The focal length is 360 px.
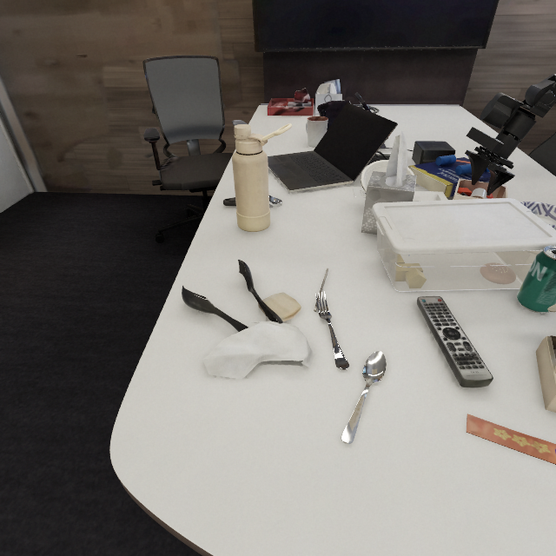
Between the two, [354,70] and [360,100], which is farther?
[354,70]

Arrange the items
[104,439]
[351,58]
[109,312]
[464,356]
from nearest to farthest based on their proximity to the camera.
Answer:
1. [464,356]
2. [104,439]
3. [109,312]
4. [351,58]

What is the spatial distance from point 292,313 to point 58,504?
1049mm

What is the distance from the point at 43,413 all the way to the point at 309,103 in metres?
2.010

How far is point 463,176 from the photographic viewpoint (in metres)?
1.152

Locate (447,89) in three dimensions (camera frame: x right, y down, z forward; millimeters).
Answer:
(993, -1099, 2116)

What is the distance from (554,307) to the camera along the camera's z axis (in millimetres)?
547

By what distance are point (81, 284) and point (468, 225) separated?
1.981 meters

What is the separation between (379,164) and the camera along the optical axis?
108.2cm

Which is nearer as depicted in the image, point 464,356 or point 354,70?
point 464,356

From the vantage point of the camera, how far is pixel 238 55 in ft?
7.754

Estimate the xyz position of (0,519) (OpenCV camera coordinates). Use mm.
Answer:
(-841, 733, 1096)

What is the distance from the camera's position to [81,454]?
125.4 centimetres

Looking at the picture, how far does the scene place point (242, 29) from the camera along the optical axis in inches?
89.75

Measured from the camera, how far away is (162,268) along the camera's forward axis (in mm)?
2155

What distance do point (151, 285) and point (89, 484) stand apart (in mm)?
1057

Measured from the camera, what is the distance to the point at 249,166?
0.866m
